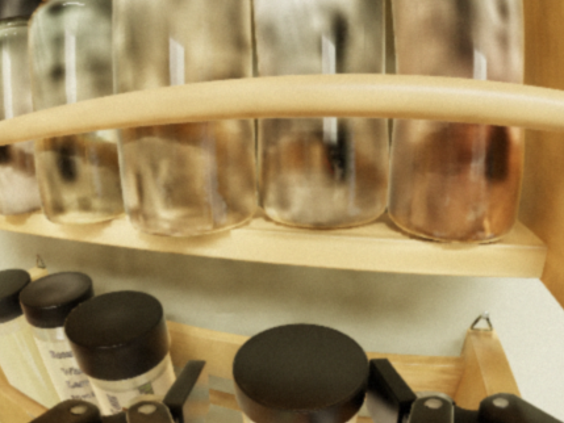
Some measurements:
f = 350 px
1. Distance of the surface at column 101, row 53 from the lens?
approximately 0.104 m
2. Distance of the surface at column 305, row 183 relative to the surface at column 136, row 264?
approximately 0.148 m
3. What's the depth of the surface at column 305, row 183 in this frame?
approximately 0.099 m
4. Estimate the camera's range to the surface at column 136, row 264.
approximately 0.204 m
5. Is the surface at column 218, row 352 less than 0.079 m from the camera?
no
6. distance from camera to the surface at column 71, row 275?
approximately 0.186 m
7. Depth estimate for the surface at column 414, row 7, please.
approximately 0.080 m
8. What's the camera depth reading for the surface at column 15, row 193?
approximately 0.128 m
